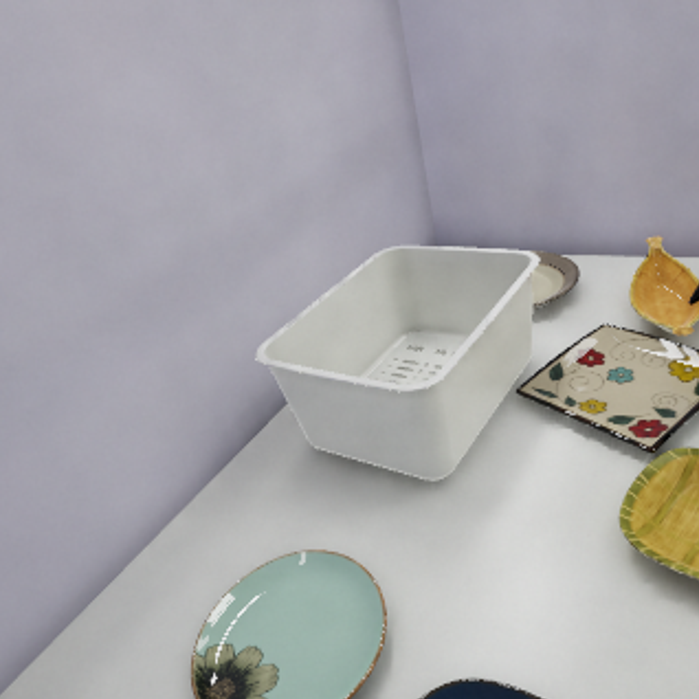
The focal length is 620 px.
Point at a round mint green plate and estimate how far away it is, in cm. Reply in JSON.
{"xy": [335, 645], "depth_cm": 60.6}
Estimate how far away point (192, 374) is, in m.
0.828
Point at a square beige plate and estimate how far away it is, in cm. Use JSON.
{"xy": [651, 392], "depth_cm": 82.3}
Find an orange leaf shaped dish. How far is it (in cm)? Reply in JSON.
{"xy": [669, 297], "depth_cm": 100.8}
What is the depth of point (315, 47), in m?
0.973
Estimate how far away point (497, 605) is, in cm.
61.5
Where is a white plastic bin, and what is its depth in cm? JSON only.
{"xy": [350, 359], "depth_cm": 95.5}
